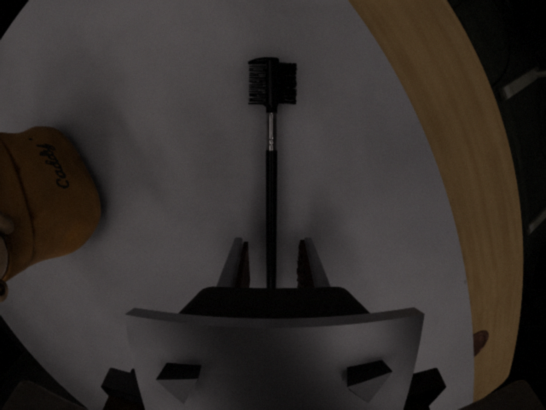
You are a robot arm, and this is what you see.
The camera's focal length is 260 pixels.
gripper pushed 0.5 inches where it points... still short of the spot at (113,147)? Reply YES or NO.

YES.

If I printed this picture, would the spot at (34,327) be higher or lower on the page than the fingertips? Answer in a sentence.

The spot at (34,327) is lower in the picture.

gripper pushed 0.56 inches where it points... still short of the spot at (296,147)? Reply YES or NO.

YES.

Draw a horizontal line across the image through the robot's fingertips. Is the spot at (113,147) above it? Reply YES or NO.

YES.

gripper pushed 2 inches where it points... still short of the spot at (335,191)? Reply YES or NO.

NO.

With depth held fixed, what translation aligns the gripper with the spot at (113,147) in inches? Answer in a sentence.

Slide 4 inches left and 2 inches up.

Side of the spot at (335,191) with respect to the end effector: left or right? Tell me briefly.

Right, that's it.

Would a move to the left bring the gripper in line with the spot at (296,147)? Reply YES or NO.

NO.

